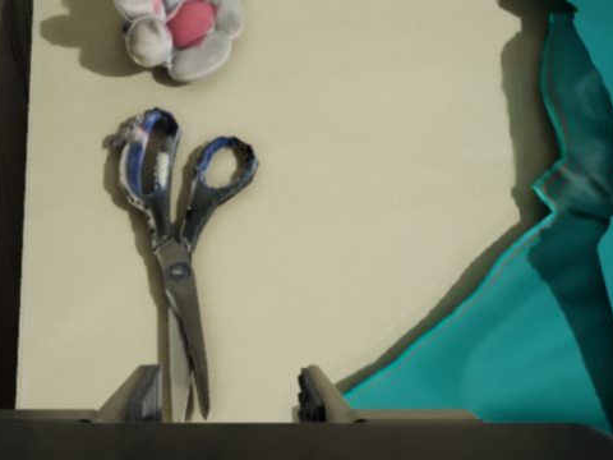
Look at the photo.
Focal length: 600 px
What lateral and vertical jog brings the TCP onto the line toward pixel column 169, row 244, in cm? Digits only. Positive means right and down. -3.5, -4.2
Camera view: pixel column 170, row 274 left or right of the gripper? left
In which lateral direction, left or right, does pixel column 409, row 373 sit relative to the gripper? right
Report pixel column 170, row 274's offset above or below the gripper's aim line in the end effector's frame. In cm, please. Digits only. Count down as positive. -2.6
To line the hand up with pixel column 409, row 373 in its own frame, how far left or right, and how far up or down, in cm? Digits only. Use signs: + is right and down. 9.0, 2.2
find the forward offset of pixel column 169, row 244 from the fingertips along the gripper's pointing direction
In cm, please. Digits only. 15.1
